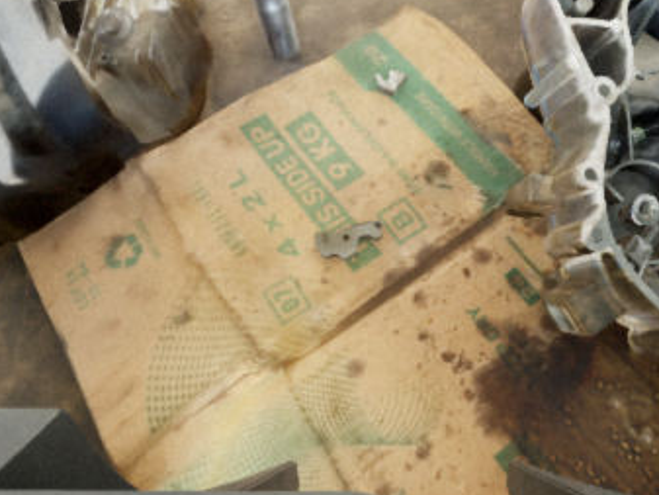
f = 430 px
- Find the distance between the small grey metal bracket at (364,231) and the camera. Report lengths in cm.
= 39.0
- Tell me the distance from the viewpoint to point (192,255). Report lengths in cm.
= 40.5
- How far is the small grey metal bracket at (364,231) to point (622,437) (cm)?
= 26.9
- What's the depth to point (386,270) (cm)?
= 38.3
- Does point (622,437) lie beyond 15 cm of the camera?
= Yep.
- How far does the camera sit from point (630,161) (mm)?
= 338
